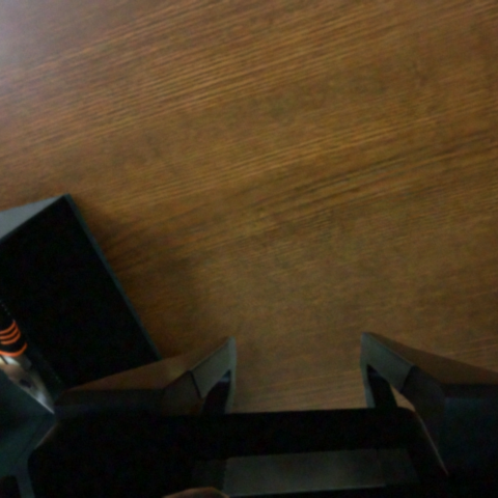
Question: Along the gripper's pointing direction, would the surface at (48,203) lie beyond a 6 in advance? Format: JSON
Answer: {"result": false}

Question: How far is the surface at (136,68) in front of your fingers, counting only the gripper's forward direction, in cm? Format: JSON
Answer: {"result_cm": 9.3}

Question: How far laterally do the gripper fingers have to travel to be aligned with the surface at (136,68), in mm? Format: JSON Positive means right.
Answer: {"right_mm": -87}

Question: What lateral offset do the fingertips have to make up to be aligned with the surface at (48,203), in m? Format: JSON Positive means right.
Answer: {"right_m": -0.148}

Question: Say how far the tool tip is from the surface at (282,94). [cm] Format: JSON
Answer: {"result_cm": 14.0}

